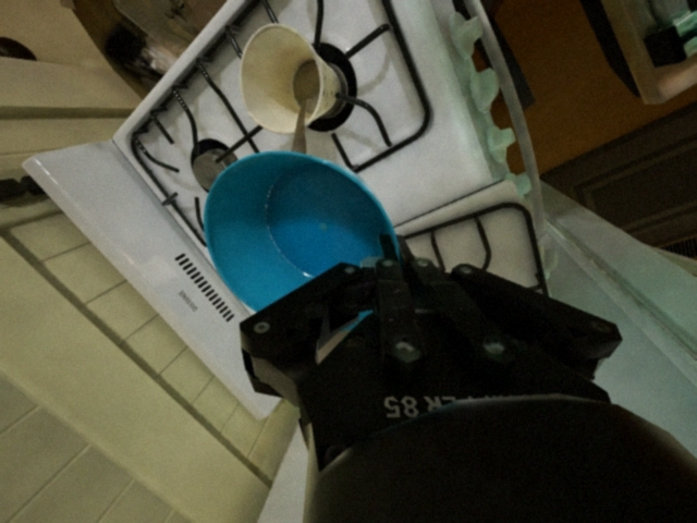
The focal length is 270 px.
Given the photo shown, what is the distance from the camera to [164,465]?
42.2 centimetres

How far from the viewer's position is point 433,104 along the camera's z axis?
32.2cm

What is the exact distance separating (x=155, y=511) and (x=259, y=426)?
21.4cm

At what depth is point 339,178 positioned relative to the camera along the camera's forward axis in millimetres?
176

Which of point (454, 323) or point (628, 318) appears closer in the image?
point (454, 323)

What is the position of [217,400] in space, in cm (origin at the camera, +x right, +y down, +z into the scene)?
(-26.6, 28.2, 54.4)

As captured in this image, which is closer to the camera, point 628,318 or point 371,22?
point 371,22

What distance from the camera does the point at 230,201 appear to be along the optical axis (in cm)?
16.7

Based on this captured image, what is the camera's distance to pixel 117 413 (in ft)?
1.31

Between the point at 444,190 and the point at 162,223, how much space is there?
0.49 metres

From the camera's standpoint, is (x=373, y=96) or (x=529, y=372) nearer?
(x=529, y=372)

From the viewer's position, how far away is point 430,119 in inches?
13.11

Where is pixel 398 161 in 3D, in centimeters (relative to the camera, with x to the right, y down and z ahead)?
(6.7, -13.5, 36.3)

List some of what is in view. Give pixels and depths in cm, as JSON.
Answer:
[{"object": "pale green panel", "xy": [663, 269], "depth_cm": 43.1}, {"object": "brown paper bag", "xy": [97, 27], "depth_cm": 49.1}, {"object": "stove grate", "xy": [266, 4], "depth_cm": 29.4}]

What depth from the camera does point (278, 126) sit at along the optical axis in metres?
0.29

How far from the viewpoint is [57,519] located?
0.33 metres

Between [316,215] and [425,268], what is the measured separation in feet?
0.33

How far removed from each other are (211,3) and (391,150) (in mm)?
395
